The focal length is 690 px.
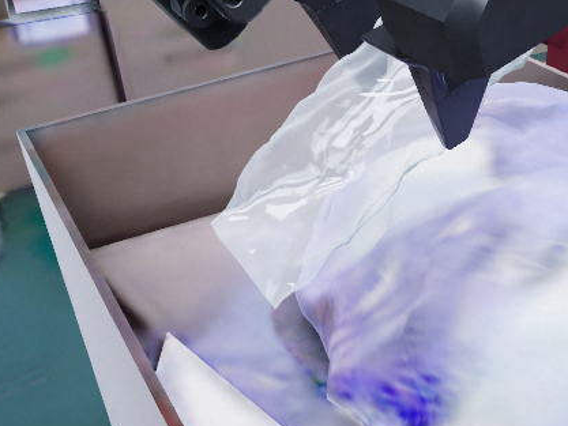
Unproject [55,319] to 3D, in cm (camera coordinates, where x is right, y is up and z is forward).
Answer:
(-33.5, -15.6, 104.5)

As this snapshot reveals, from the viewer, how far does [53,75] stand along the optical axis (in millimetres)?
1274

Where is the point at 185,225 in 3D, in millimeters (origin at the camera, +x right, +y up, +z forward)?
(-75, -9, 539)

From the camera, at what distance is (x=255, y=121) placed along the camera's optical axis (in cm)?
53.6

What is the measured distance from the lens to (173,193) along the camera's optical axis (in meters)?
0.536

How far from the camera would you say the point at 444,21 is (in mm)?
172

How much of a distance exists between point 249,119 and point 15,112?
0.892m

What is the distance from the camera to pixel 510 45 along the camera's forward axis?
0.178m

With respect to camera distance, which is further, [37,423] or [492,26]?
[37,423]

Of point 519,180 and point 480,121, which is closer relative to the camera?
point 519,180

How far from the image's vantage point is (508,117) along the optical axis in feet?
1.308

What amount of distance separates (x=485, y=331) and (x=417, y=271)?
0.054 m

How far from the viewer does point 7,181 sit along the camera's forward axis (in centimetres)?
135.1

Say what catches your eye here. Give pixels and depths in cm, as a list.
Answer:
- clear plastic bag (324, 159): 27.2 cm

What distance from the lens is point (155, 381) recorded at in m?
0.272

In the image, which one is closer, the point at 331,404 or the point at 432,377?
the point at 432,377

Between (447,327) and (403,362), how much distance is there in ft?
0.092

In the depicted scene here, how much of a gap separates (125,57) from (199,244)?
88.7 cm
